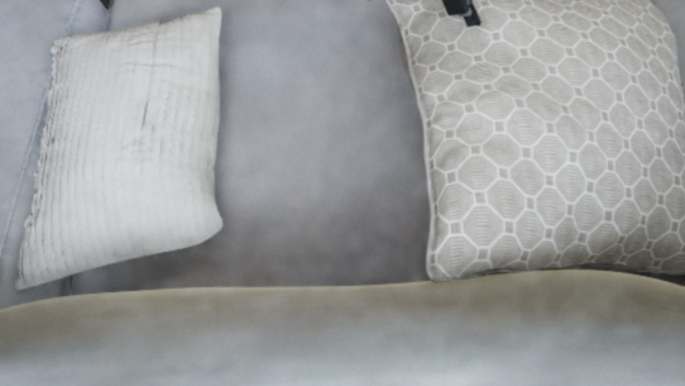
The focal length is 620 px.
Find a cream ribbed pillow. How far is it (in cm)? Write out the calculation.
Position in the image: (161, 170)
Edge pixels: (117, 30), (118, 261)
Size in the image = sqrt((118 - 117)^2 + (261 - 30)^2) = 231 px
True size ≈ 35.1 cm
Distance from the camera = focal length * true size / size in the image = 620 * 35.1 / 231 = 94.2 cm
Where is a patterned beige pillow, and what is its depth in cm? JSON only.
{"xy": [506, 103], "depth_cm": 79.0}
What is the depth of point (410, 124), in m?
1.015
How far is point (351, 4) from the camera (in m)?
1.138
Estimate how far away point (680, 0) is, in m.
1.093
